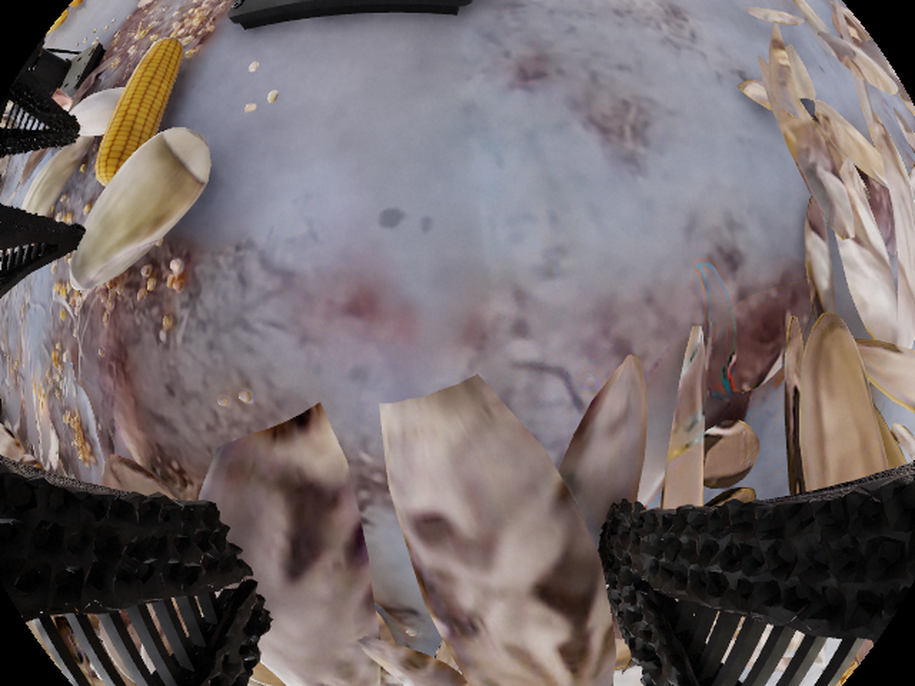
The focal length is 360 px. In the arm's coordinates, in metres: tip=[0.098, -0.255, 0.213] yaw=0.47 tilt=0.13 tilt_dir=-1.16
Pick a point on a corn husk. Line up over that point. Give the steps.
Corn husk: at (107, 246)
Going straight down, the gripper lands at: (455, 397)
Error right in the image ~ -0.217 m
Error up in the image ~ 0.097 m
Image right, in the arm's axes = (cos(yaw), sin(yaw)) = (cos(0.47), sin(0.47)) = (0.892, 0.453)
Image up, in the arm's axes = (-sin(yaw), cos(yaw)) = (-0.453, 0.892)
Move = error right * image right + error up * image up = -0.217 * (0.892, 0.453) + 0.097 * (-0.453, 0.892) = (-0.238, -0.012) m
Target = tip + move = (0.098, -0.255) + (-0.238, -0.012) = (-0.140, -0.267) m
Length of the move = sqrt((-0.238)**2 + (-0.012)**2) = 0.238 m
Lined up to begin with (within 0.02 m)? 0.238 >= 0.02, so no
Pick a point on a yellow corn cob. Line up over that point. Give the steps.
Yellow corn cob: at (117, 145)
Going straight down, the gripper lands at: (455, 397)
Error right in the image ~ -0.245 m
Error up in the image ~ 0.180 m
Image right, in the arm's axes = (cos(yaw), sin(yaw)) = (cos(0.47), sin(0.47)) = (0.892, 0.453)
Image up, in the arm's axes = (-sin(yaw), cos(yaw)) = (-0.453, 0.892)
Move = error right * image right + error up * image up = -0.245 * (0.892, 0.453) + 0.180 * (-0.453, 0.892) = (-0.300, 0.050) m
Target = tip + move = (0.098, -0.255) + (-0.300, 0.050) = (-0.202, -0.205) m
Length of the move = sqrt((-0.300)**2 + 0.050**2) = 0.304 m
Lined up to begin with (within 0.02 m)? 0.304 >= 0.02, so no
